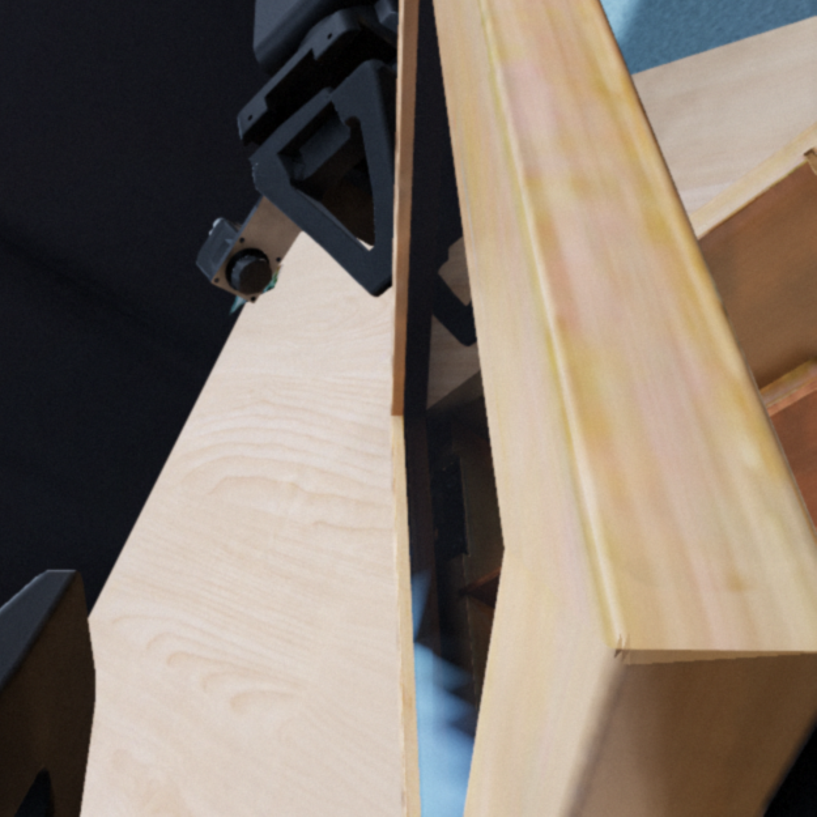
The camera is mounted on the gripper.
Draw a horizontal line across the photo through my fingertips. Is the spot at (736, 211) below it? No.
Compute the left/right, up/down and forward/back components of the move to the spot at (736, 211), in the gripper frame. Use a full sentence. The hand-frame displacement from the fingertips to the spot at (736, 211) is 0.114 metres right, 0.050 metres down and 0.206 metres forward.
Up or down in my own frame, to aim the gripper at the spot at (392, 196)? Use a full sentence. For pointing at the spot at (392, 196), the required vertical shift in the gripper's own frame is down.
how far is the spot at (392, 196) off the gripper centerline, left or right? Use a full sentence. The horizontal offset in the image from the tool tip to the spot at (392, 196) is 0.022 metres right.
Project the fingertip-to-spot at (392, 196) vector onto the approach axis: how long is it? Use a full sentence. The approach depth from the fingertips to the spot at (392, 196) is about 0.261 metres.
